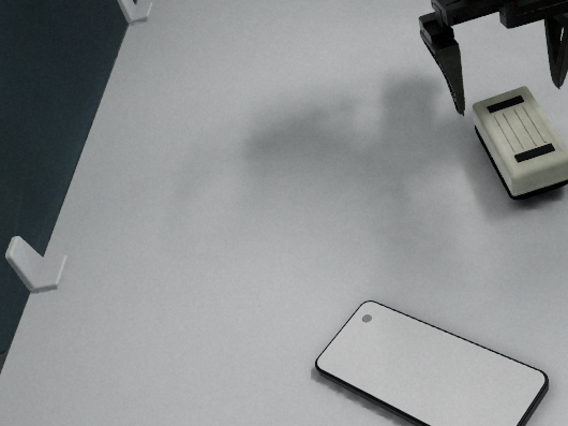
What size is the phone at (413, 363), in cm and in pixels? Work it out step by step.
Real size: about 15.9 cm
Opposite edges: (342, 326), (526, 423)
Size in pixels = sqrt((526 - 342)^2 + (423 - 326)^2) = 208 px
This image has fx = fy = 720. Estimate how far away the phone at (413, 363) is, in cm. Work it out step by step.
Distance from the camera = focal length * real size / size in pixels = 720 * 15.9 / 208 = 55.0 cm
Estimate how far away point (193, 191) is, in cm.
77.7
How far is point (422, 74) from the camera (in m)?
0.78
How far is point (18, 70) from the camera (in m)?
0.80
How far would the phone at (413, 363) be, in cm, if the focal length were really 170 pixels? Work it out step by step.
Distance from the camera = focal length * real size / size in pixels = 170 * 15.9 / 208 = 13.0 cm
